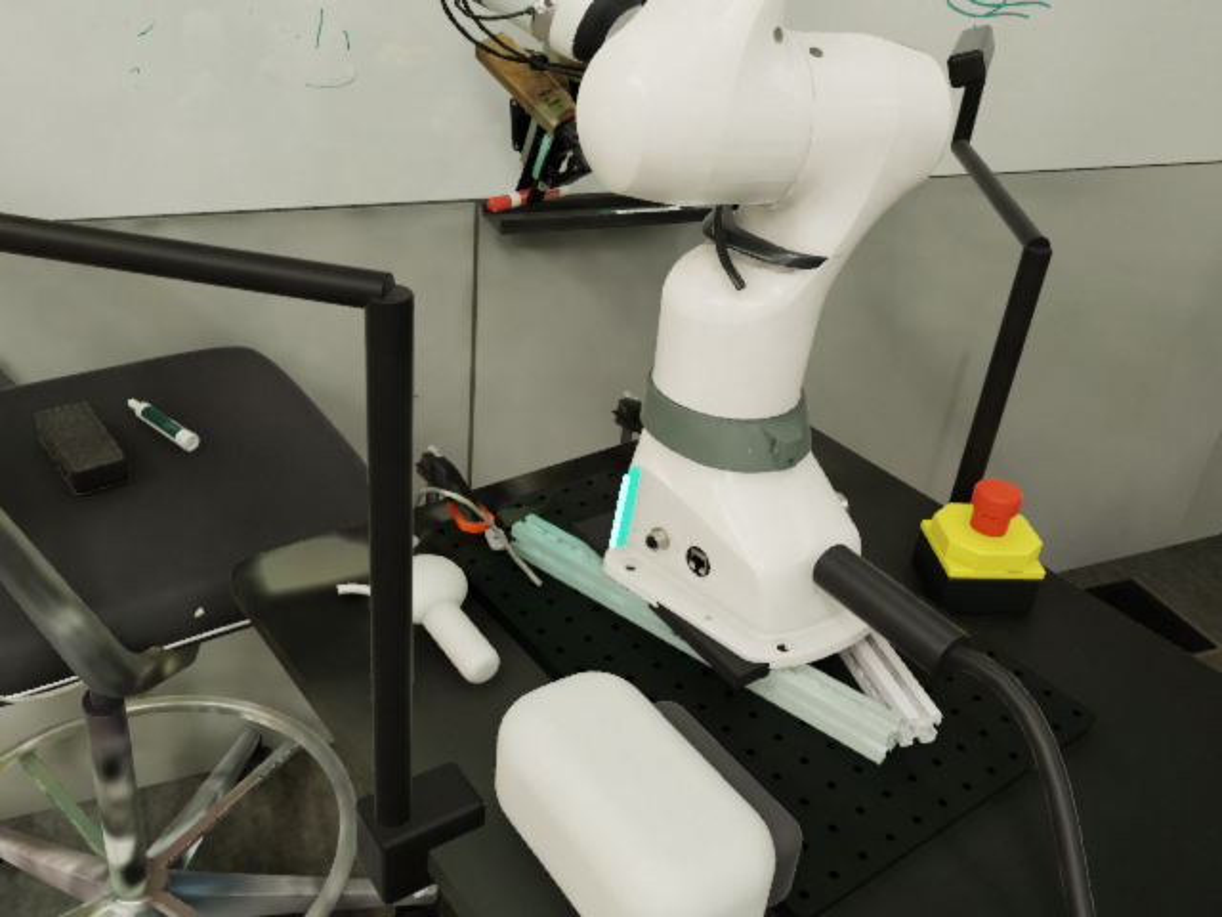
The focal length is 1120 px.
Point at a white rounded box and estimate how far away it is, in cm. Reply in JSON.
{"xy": [686, 826], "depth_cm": 58.4}
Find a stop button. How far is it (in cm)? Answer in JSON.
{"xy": [965, 574], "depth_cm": 88.1}
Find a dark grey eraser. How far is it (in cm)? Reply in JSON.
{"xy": [65, 425], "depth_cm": 110.7}
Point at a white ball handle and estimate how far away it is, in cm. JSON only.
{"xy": [474, 656], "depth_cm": 77.1}
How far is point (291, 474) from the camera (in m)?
1.123
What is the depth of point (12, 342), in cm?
130.4
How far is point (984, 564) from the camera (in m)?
0.878
